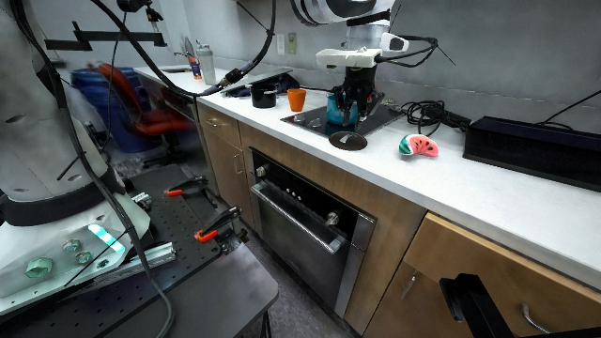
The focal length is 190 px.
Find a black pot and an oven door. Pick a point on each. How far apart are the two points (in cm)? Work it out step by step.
Black pot: at (267, 98), depth: about 81.5 cm
Oven door: at (282, 224), depth: about 87.3 cm
Gap in the image plane: about 55.0 cm
Depth gap = 87.3 - 81.5 = 5.8 cm
Straight-line distance = sqrt(gap in the image plane^2 + depth gap^2) = sqrt(55.0^2 + 5.8^2) = 55.3 cm
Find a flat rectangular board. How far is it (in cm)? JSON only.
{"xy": [241, 85], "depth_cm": 97.2}
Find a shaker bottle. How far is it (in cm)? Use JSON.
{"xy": [205, 56], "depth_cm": 116.5}
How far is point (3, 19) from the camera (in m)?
0.21
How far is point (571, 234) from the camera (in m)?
0.31
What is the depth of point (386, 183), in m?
0.43
